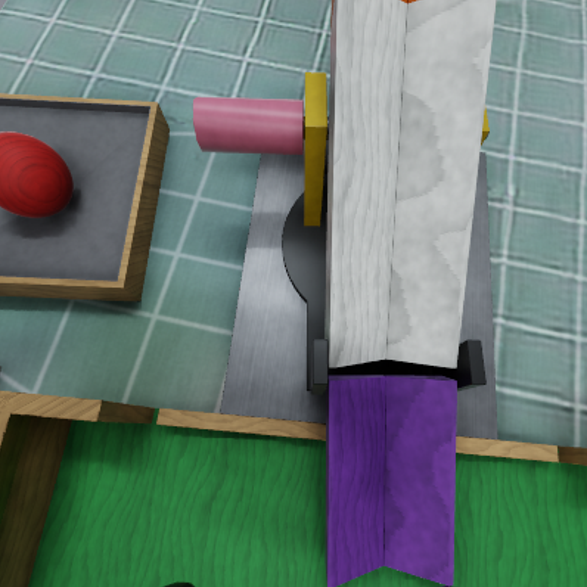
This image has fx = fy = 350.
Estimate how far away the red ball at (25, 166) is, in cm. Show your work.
Physical size ≈ 4.0 cm
Opposite edges: (5, 209), (39, 140)
Apparent size = √((39 - 5)² + (209 - 140)²) = 77 px
Distance = focal length · physical size / apparent size = 350 · 4.0 / 77 = 18.2 cm
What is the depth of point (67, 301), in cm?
19.5
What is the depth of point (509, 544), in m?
0.168
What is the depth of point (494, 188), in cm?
22.4
